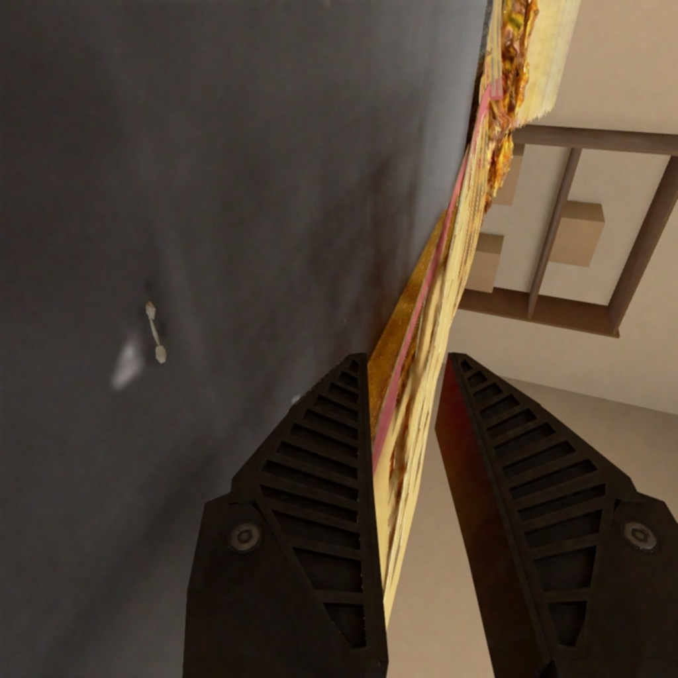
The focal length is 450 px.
<question>Ranking the yellow cardboard sheet seen at (414,490) and pixel (128,425) by distance from the camera, which comes out farther?</question>
<answer>The yellow cardboard sheet seen at (414,490).</answer>
<question>Give the depth of pixel (196,369) relative to the camera. Use centimeters.</question>
<answer>9.2 centimetres.</answer>
<question>Depth reading at pixel (280,2) (centimeters)?</question>
<answer>9.3 centimetres.</answer>
<question>Find the depth of pixel (69,295). Use centimeters.</question>
<answer>6.0 centimetres.</answer>
<question>does pixel (575,10) exceed 60 centimetres in distance from the camera</question>
<answer>Yep.</answer>
<question>What distance is pixel (36,622) from the camera at (centimeters)?</question>
<answer>6.6 centimetres.</answer>
<question>How far away from the viewer does pixel (26,279) sit (centimeters)?</question>
<answer>5.4 centimetres.</answer>
